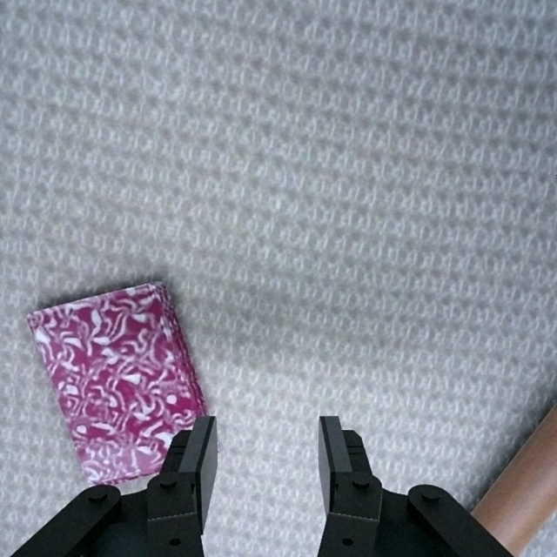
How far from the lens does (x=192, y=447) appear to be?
178 millimetres

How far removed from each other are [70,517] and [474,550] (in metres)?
0.10

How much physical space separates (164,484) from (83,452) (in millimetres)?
116

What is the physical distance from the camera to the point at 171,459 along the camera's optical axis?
0.586 feet

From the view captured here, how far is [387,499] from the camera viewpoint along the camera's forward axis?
0.16 m

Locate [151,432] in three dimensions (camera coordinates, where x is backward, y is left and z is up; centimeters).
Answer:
(-25.4, 5.7, -7.0)

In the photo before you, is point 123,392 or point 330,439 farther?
point 123,392

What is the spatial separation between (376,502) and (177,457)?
0.216 feet

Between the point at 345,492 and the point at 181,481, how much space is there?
0.05 meters

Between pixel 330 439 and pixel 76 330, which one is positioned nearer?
pixel 330 439

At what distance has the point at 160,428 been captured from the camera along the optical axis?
25.4cm

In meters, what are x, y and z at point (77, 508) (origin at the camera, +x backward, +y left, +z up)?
(-0.148, 0.053, -0.061)

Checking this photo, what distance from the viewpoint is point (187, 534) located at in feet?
0.43

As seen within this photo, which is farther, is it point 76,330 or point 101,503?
point 76,330

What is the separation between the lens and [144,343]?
0.798 ft

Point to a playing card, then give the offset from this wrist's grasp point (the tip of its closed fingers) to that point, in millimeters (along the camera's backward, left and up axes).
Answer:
(174,316), offset (-45, 41, 43)

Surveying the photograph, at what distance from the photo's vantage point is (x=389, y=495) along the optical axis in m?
0.16

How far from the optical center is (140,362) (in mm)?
245
